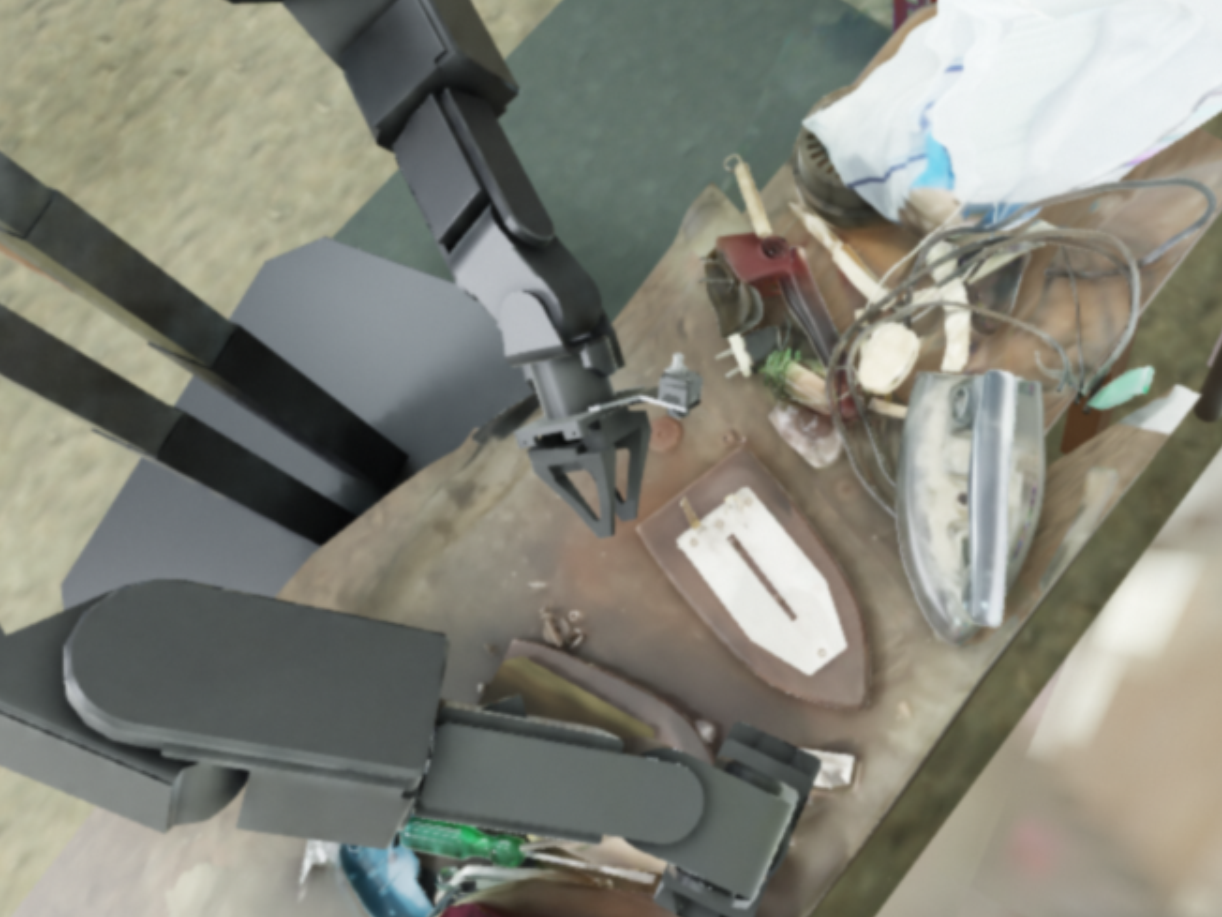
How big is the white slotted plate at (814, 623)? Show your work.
Actual size ≈ 16.6 cm
Edges: (710, 512), (828, 661)
Apparent size = √((828 − 710)² + (661 − 512)²) = 190 px
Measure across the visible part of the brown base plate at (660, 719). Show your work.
Actual size ≈ 19.2 cm
Edges: (511, 643), (706, 743)
Apparent size = √((706 − 511)² + (743 − 643)²) = 219 px
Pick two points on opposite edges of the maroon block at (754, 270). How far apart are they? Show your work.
Actual size ≈ 10.0 cm
Edges: (706, 290), (805, 251)
Apparent size = √((805 − 706)² + (290 − 251)²) = 106 px
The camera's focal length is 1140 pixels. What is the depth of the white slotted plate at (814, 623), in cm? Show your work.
Distance = focal length × actual size / apparent size = 1140 × 16.6 / 190 = 99.6 cm
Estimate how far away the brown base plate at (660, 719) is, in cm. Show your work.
Distance = focal length × actual size / apparent size = 1140 × 19.2 / 219 = 99.9 cm
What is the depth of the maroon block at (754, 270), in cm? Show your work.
Distance = focal length × actual size / apparent size = 1140 × 10.0 / 106 = 107.5 cm
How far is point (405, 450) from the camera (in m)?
1.396
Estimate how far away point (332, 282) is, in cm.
150.2
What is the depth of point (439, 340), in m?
1.444
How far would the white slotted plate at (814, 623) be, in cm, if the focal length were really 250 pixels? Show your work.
Distance = focal length × actual size / apparent size = 250 × 16.6 / 190 = 21.8 cm
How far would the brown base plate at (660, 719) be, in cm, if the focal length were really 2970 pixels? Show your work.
Distance = focal length × actual size / apparent size = 2970 × 19.2 / 219 = 260.4 cm
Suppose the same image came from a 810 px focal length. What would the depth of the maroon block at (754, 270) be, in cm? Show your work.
Distance = focal length × actual size / apparent size = 810 × 10.0 / 106 = 76.4 cm
